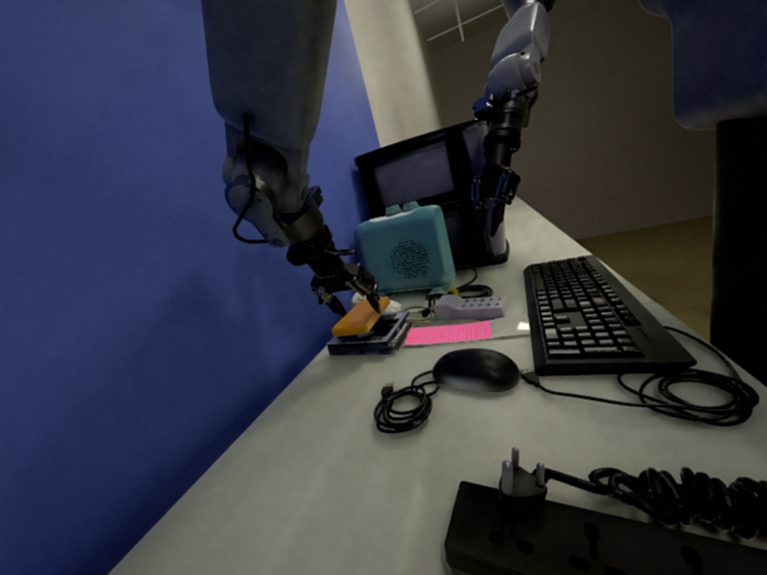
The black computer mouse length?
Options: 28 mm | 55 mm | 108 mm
108 mm
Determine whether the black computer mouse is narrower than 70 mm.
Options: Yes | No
Yes
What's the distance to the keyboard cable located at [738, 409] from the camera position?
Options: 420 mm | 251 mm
251 mm
